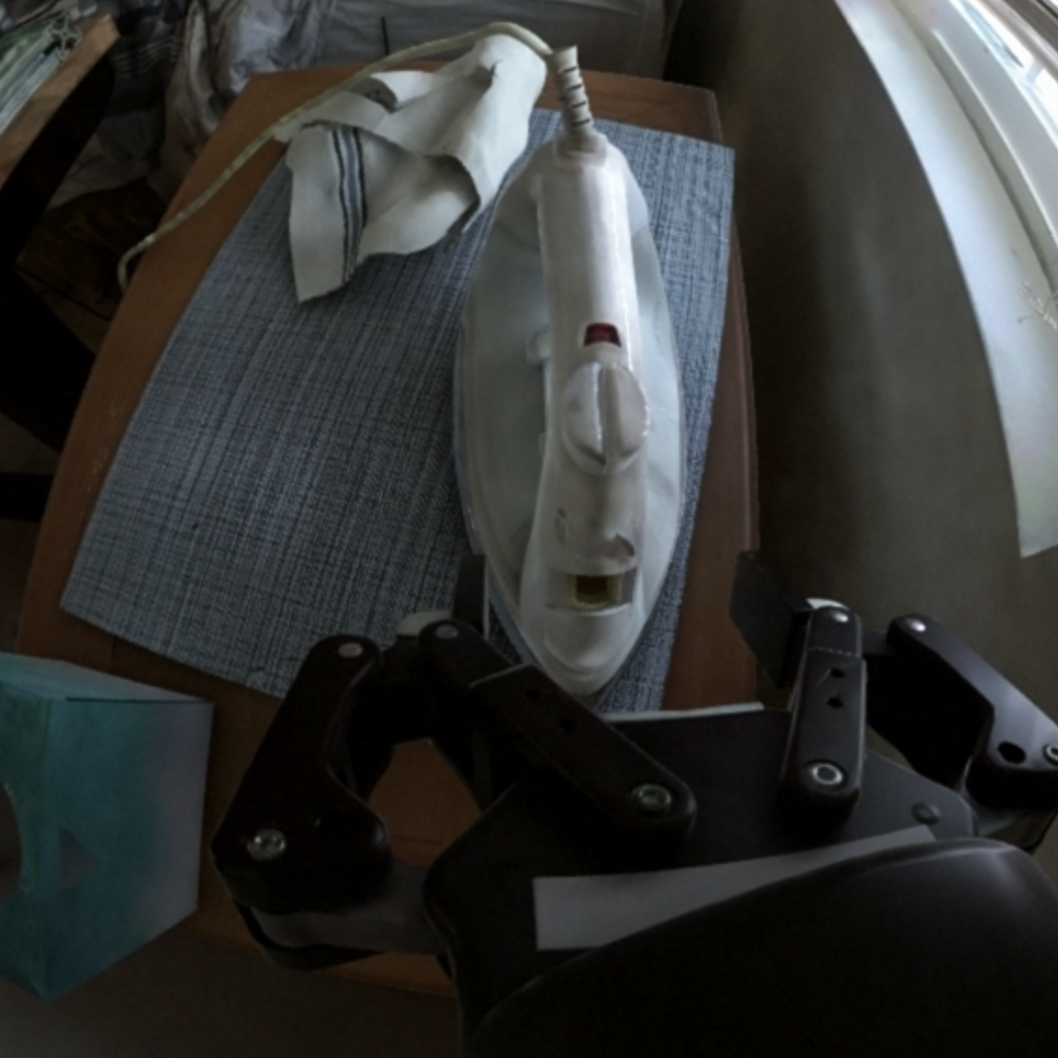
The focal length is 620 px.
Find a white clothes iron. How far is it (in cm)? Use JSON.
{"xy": [573, 226], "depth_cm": 20.3}
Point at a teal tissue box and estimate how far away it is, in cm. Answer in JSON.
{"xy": [47, 818], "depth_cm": 14.1}
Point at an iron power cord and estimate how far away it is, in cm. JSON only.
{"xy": [418, 51], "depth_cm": 20.4}
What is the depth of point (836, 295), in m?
0.377
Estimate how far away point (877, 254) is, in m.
0.316
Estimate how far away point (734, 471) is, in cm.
31.6
